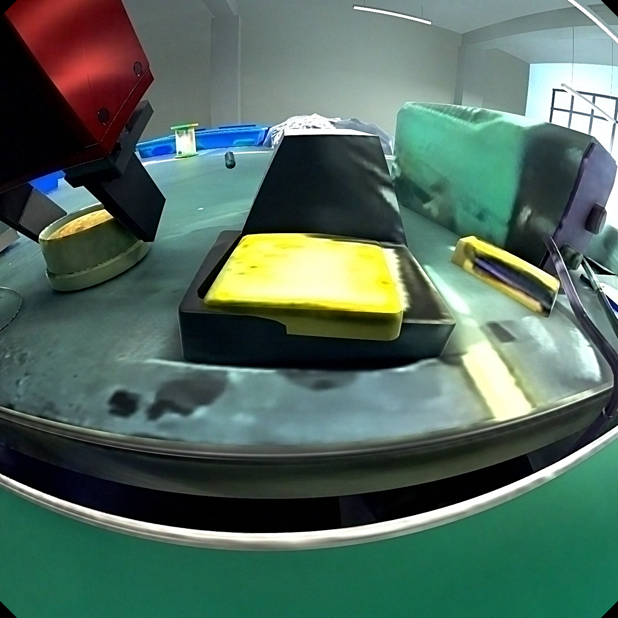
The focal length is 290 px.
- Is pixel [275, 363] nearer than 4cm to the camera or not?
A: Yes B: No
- B
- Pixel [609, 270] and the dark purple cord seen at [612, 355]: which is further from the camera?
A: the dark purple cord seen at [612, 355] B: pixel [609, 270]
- B
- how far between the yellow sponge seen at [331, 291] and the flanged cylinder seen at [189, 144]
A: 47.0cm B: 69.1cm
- B
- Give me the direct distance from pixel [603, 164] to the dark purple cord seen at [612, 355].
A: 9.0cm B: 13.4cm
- B
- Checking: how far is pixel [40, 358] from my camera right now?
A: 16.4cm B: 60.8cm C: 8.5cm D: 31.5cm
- C
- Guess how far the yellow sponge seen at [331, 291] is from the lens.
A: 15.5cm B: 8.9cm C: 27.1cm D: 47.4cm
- B
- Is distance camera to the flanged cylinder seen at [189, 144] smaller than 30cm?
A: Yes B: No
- B
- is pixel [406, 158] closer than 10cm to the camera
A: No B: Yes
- A
